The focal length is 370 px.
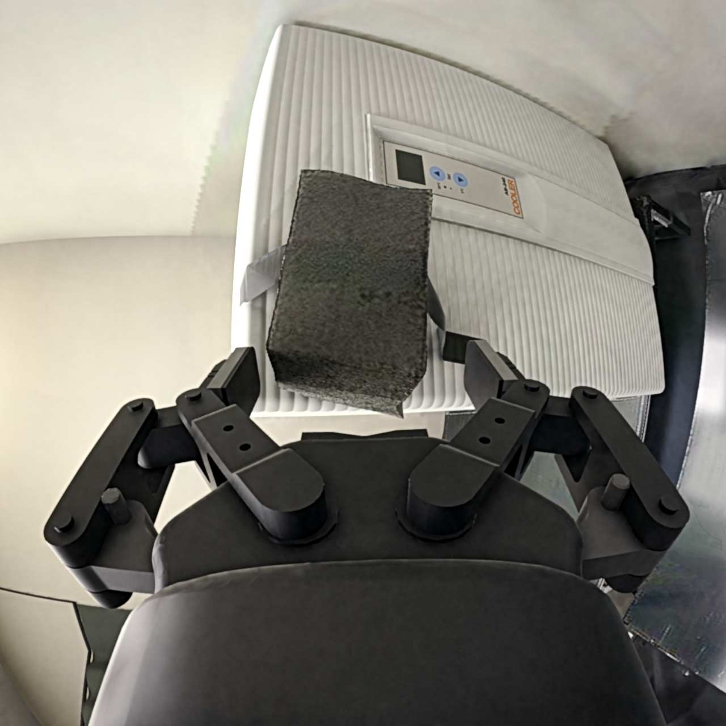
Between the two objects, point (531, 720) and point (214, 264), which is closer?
point (531, 720)

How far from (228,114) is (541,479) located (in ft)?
2.454

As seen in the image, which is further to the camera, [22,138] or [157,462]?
[22,138]

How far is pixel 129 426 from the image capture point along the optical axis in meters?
0.087

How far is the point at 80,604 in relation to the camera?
2.798 feet

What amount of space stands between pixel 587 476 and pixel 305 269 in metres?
0.122

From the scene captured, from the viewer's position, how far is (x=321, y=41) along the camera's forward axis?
239 millimetres

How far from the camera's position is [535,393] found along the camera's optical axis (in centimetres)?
9.9

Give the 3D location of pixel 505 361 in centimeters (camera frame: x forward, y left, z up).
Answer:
(13.1, -5.3, 0.1)

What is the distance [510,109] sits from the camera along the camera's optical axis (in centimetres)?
30.0

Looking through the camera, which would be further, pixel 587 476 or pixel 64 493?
pixel 587 476

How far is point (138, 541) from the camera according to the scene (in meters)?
0.061

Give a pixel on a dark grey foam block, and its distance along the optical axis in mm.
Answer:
(348, 230), 148 mm

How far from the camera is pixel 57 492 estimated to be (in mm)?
860

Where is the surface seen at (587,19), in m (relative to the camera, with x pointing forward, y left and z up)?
(0.184, -0.204, 0.312)

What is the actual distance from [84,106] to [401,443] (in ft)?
1.864

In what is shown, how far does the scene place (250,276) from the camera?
0.583 feet

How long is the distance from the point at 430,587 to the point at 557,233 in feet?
1.077
